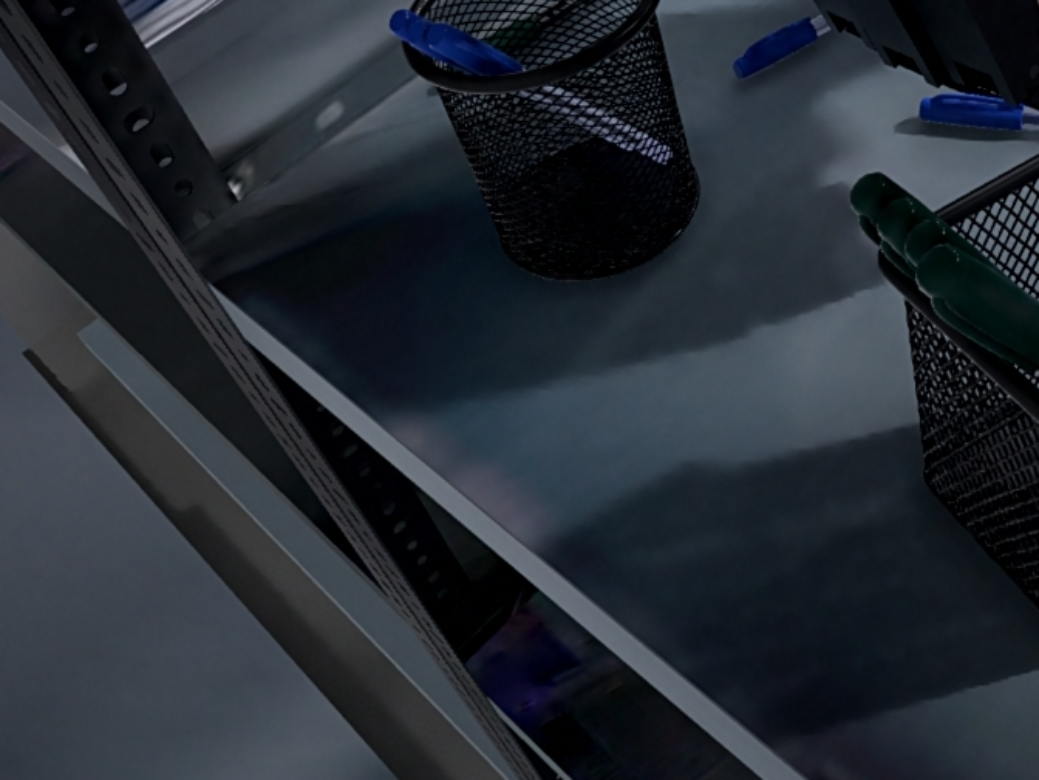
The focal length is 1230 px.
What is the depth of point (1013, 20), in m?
0.35
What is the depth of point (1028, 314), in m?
0.25
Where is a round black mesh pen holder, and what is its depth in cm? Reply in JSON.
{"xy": [596, 198], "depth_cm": 49.4}
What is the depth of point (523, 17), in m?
0.58
